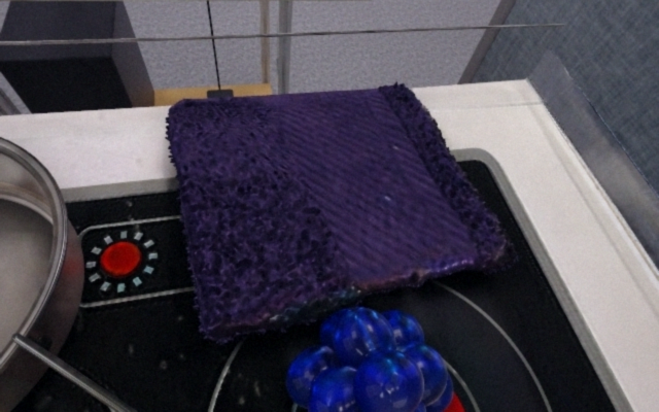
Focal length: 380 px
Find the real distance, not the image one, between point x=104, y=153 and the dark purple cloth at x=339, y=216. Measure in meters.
0.101m

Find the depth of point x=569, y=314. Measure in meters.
0.140m

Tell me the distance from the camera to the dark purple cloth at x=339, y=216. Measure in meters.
0.133m

